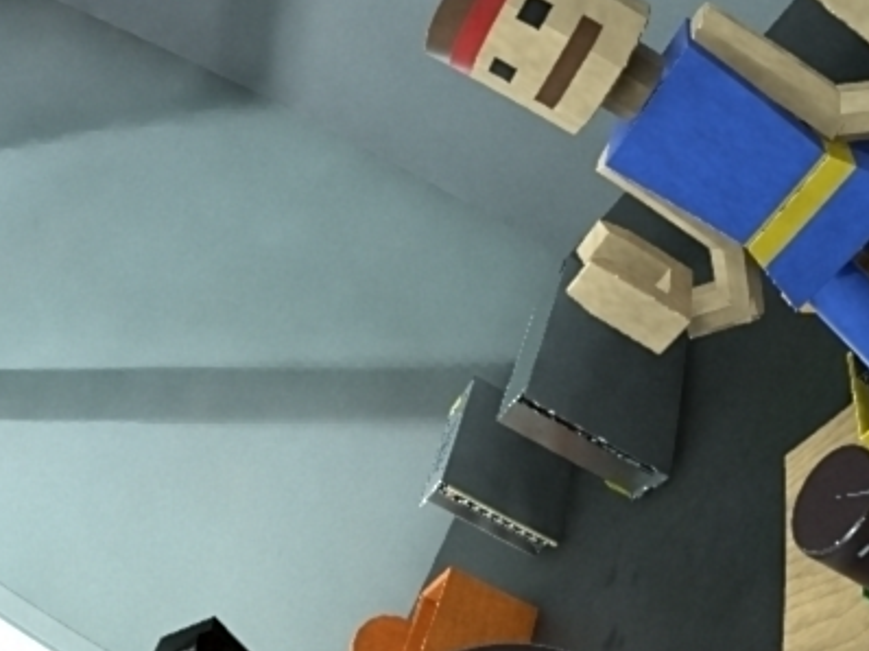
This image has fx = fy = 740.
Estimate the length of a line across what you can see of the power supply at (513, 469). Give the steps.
Actual size ~ 10.5 cm
Edges: (441, 440), (567, 491)
Size in pixels = sqrt((567 - 441)**2 + (491 - 440)**2) = 136 px
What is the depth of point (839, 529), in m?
0.139
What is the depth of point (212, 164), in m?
0.960
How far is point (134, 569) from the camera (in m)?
0.755
